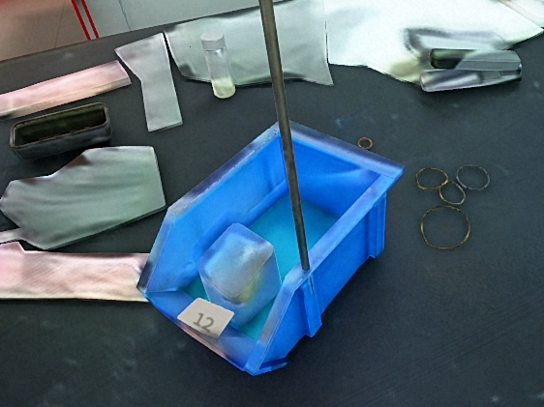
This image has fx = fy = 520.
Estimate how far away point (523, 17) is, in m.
0.707
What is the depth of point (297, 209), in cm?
30.1
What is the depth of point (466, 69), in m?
0.597
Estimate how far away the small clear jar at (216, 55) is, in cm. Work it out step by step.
Physical size ≈ 7.9 cm
Opposite edges: (210, 31), (227, 97)
Size in the image = √((227 − 210)² + (97 − 31)²) = 68 px
Depth = focal length × physical size / size in the image = 520 × 7.9 / 68 = 60.4 cm
